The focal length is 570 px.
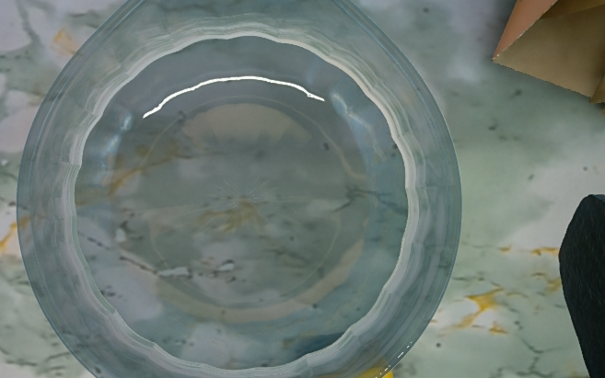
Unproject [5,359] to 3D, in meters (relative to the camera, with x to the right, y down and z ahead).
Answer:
(-0.100, 0.057, 0.182)

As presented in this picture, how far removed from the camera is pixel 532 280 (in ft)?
0.656

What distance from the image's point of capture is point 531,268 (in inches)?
7.88

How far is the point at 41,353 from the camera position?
0.183 meters

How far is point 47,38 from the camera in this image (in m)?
0.185

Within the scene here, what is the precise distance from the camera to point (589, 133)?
20.3 centimetres

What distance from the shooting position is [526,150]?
0.200m

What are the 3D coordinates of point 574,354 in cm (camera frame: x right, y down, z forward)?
(9.0, 5.6, 20.1)

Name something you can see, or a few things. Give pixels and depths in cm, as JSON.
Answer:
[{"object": "clear jug", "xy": [298, 139], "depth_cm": 18.9}]

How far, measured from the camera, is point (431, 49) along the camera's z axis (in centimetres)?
19.8

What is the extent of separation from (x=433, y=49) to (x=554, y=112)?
4.7 centimetres

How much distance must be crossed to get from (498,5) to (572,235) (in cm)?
13.2

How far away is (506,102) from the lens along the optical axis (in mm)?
200
